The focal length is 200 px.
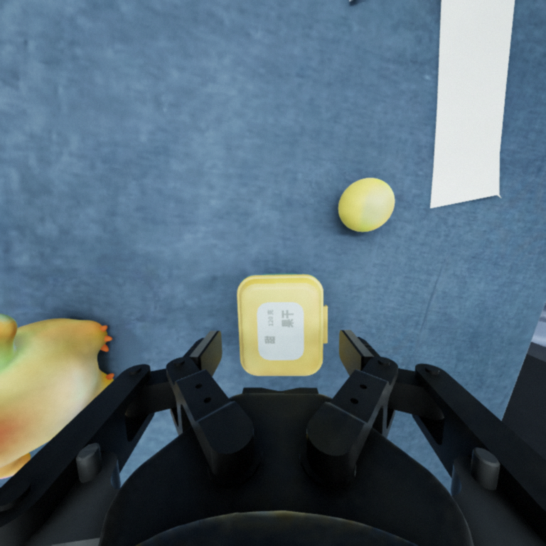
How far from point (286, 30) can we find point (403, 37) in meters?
0.116

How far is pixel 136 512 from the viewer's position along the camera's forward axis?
0.143 feet

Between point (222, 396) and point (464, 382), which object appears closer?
point (222, 396)

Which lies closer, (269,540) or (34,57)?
(269,540)

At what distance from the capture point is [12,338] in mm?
171

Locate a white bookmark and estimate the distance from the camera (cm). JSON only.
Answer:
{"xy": [459, 79], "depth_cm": 19.8}

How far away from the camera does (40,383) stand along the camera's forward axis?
0.179m

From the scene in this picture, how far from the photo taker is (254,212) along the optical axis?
223 mm

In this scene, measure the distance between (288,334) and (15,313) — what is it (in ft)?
1.151

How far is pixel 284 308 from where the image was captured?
15.9cm

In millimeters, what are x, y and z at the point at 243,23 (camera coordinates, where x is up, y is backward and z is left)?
(252, -199, 30)

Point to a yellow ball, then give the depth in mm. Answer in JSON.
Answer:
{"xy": [363, 195], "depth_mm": 172}

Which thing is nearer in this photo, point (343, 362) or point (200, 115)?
point (343, 362)

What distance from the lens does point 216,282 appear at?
0.772 ft

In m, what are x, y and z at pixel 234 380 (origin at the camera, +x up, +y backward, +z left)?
(-0.137, -0.251, 0.049)

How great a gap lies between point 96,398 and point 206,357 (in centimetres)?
4.8

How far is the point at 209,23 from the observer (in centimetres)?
20.0

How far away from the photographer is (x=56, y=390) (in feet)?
0.611

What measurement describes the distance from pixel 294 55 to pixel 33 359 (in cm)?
38.8
